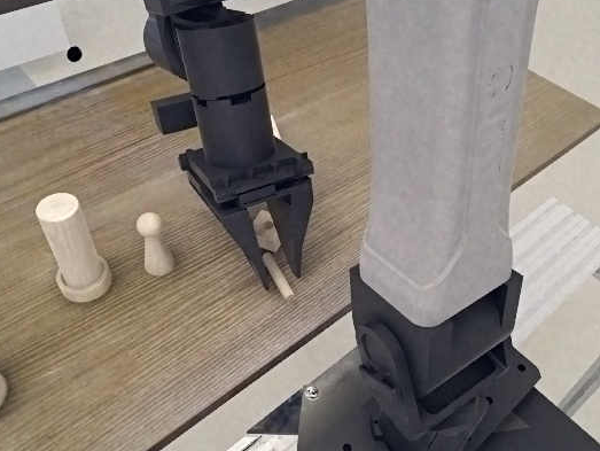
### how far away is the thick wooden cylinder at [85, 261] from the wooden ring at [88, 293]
32 millimetres

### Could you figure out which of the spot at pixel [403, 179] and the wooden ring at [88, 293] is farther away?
the wooden ring at [88, 293]

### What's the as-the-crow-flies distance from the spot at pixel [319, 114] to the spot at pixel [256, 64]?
238 millimetres

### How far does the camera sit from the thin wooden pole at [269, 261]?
482 millimetres

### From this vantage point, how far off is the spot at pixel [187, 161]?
471 millimetres

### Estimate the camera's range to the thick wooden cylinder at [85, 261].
435 millimetres

